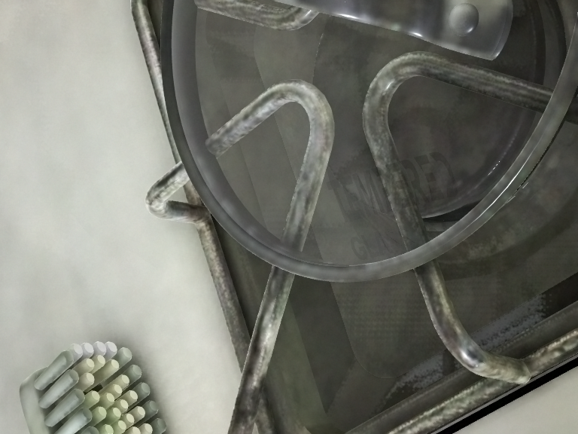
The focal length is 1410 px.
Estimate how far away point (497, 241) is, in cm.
44.3
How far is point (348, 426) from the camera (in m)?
0.473
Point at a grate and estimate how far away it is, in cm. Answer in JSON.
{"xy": [265, 340], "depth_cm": 43.3}
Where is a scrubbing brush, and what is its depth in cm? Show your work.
Location: (42, 396)
Opposite edges: (19, 387), (149, 387)
Span in the image = 149 - 19 = 130 px
True span ~ 4.7 cm
Distance from the camera = focal length * true span / span in the image = 1410 * 4.7 / 130 = 51.0 cm
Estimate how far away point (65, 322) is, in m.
0.562
